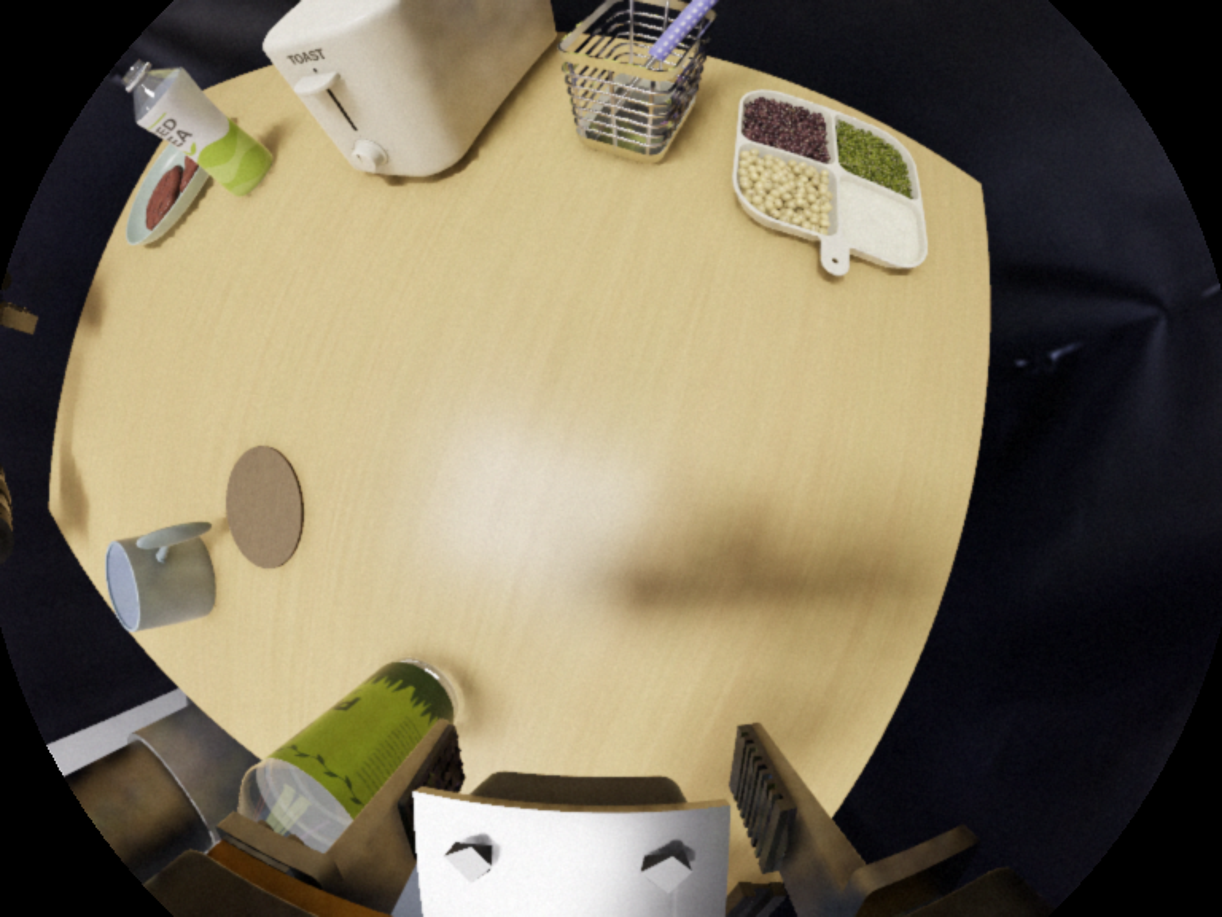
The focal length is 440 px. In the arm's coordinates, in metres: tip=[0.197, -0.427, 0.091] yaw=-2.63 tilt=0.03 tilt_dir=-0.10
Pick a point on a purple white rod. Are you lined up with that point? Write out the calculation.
Purple white rod: pixel (692, 10)
Spot straight below the gripper: (611, 605)
Error right in the image: about 0.055 m
Error up in the image: about 0.394 m
Image right, in the arm's axes = (cos(yaw), sin(yaw)) = (cos(-2.63), sin(-2.63)) = (-0.872, -0.490)
Image up, in the arm's axes = (-sin(yaw), cos(yaw)) = (0.490, -0.872)
Move = error right * image right + error up * image up = 0.055 * (-0.872, -0.490) + 0.394 * (0.490, -0.872) = (0.145, -0.371) m
New position = tip + move = (0.197, -0.427) + (0.145, -0.371) = (0.342, -0.798) m
Length of the move = sqrt(0.145^2 + (-0.371)^2) = 0.398 m
Lined up (within 0.02 m)? 0.398 >= 0.02, so no
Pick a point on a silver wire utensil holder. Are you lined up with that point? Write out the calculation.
Silver wire utensil holder: pixel (643, 139)
Spot straight below the gripper: (611, 605)
Error right in the image: about 0.023 m
Error up in the image: about 0.348 m
Image right, in the arm's axes = (cos(yaw), sin(yaw)) = (cos(-2.63), sin(-2.63)) = (-0.872, -0.490)
Image up, in the arm's axes = (-sin(yaw), cos(yaw)) = (0.490, -0.872)
Move = error right * image right + error up * image up = 0.023 * (-0.872, -0.490) + 0.348 * (0.490, -0.872) = (0.150, -0.315) m
New position = tip + move = (0.197, -0.427) + (0.150, -0.315) = (0.347, -0.742) m
Length of the move = sqrt(0.150^2 + (-0.315)^2) = 0.349 m
Lined up (within 0.02 m)? 0.349 >= 0.02, so no
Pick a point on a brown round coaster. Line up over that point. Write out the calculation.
Brown round coaster: pixel (277, 503)
Spot straight below the gripper: (611, 605)
Error right in the image: about -0.266 m
Error up in the image: about 0.058 m
Image right, in the arm's axes = (cos(yaw), sin(yaw)) = (cos(-2.63), sin(-2.63)) = (-0.872, -0.490)
Image up, in the arm's axes = (-sin(yaw), cos(yaw)) = (0.490, -0.872)
Move = error right * image right + error up * image up = -0.266 * (-0.872, -0.490) + 0.058 * (0.490, -0.872) = (0.260, 0.080) m
New position = tip + move = (0.197, -0.427) + (0.260, 0.080) = (0.457, -0.347) m
Length of the move = sqrt(0.260^2 + 0.080^2) = 0.272 m
Lined up to begin with (within 0.02 m)? 0.272 >= 0.02, so no
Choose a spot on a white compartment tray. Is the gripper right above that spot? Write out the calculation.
White compartment tray: pixel (794, 163)
Spot straight below the gripper: (611, 605)
Error right in the image: about 0.139 m
Error up in the image: about 0.321 m
Image right, in the arm's axes = (cos(yaw), sin(yaw)) = (cos(-2.63), sin(-2.63)) = (-0.872, -0.490)
Image up, in the arm's axes = (-sin(yaw), cos(yaw)) = (0.490, -0.872)
Move = error right * image right + error up * image up = 0.139 * (-0.872, -0.490) + 0.321 * (0.490, -0.872) = (0.036, -0.348) m
New position = tip + move = (0.197, -0.427) + (0.036, -0.348) = (0.233, -0.775) m
Length of the move = sqrt(0.036^2 + (-0.348)^2) = 0.350 m
Lined up (within 0.02 m)? 0.350 >= 0.02, so no
